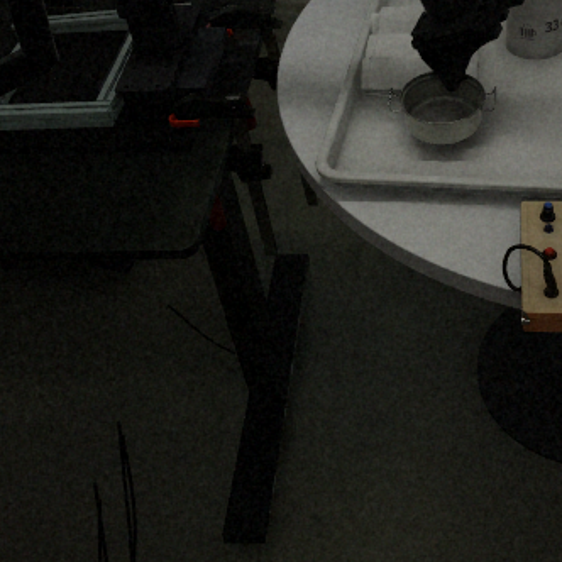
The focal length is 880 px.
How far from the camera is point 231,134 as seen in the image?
1.085 m

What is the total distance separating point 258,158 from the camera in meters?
1.111

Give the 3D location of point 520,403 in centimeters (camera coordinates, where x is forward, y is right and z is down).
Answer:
(159.4, 43.6, 22.2)

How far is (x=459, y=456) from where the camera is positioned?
157.0 cm

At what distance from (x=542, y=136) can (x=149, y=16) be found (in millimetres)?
506

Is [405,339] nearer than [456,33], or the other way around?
[456,33]

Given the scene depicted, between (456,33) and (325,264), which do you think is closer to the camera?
(456,33)

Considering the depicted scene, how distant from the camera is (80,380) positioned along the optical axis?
1842 millimetres

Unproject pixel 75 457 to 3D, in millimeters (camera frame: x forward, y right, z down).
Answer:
(1722, -370, 317)

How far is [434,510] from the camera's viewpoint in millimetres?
1515

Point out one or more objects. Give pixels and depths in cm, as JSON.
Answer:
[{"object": "white mug", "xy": [537, 26], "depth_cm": 104.9}, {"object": "silver pot", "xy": [432, 109], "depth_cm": 102.4}]

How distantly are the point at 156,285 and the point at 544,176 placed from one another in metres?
1.182

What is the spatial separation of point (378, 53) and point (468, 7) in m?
0.217

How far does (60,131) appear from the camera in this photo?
1125mm

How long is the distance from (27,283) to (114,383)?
38.2 cm

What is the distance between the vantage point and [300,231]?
201.3cm

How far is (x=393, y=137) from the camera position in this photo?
40.63 inches
